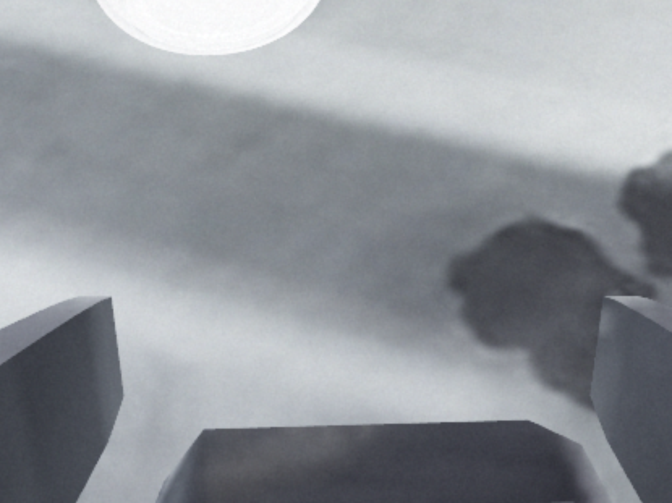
> distance camera point (669, 440)
Reply in plain English.
The depth at point (669, 440) is 103 millimetres.
> Check which of point (144, 220) and point (229, 456) is farther from the camera. Reply in plain English.
In terms of distance to the camera, between point (144, 220) and point (229, 456) the larger belongs to point (144, 220).
> I'd like the distance from the camera to point (144, 456). Reply in plain English.
Along the camera's viewing axis, point (144, 456) is 150 millimetres out.
> Depth to point (454, 343), please. Reply in plain English.
The camera sees point (454, 343) at a depth of 167 millimetres.
